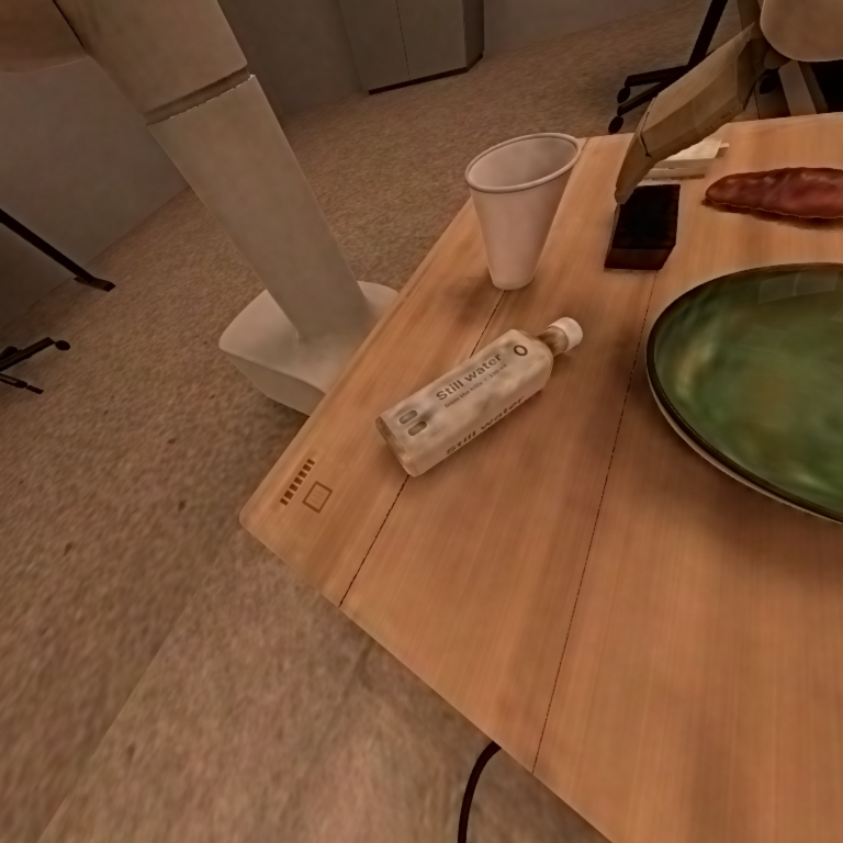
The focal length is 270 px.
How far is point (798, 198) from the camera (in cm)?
28.0
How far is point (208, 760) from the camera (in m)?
0.551
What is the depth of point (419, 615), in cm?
20.3
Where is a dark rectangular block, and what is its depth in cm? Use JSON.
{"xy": [633, 234], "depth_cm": 30.1}
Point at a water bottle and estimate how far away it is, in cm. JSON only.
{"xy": [437, 406], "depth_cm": 22.5}
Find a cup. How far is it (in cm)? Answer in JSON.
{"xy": [510, 235], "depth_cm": 27.6}
